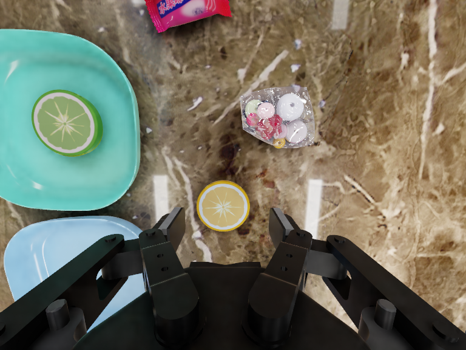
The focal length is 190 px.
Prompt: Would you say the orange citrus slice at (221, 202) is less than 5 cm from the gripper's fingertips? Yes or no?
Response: Yes.

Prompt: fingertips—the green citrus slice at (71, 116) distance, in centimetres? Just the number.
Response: 14.5

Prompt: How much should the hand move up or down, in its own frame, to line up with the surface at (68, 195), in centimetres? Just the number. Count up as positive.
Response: +1.1

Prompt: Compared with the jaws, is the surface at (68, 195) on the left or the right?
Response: left

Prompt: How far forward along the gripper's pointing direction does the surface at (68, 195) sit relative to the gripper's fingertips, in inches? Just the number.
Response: 1.1

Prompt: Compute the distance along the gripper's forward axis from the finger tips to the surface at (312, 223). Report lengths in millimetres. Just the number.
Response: 37

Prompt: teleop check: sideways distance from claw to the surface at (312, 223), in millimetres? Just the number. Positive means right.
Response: +86

